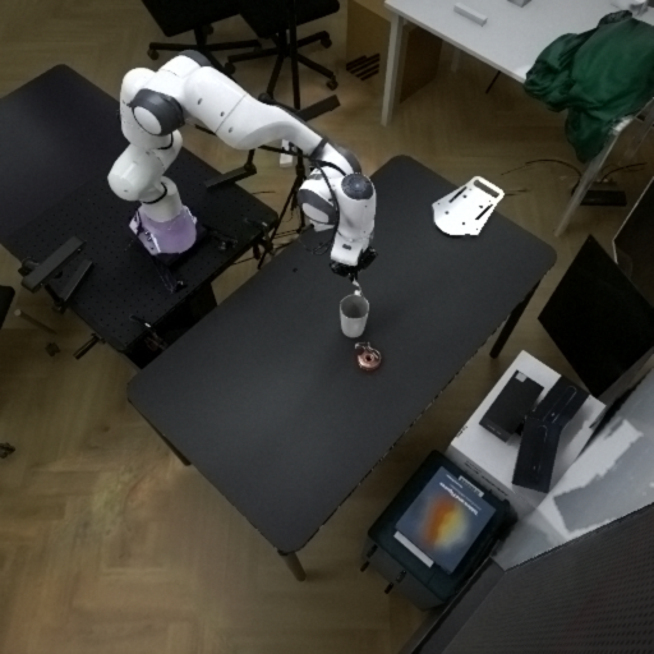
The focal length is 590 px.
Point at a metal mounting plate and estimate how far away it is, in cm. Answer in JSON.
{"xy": [456, 219], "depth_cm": 198.7}
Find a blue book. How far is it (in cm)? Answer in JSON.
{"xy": [440, 534], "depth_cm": 172.8}
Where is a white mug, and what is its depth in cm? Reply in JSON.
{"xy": [354, 316], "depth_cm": 180.2}
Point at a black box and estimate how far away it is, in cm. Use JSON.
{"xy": [537, 446], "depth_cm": 170.4}
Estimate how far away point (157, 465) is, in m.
2.354
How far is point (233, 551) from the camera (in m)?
2.196
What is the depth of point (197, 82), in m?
1.195
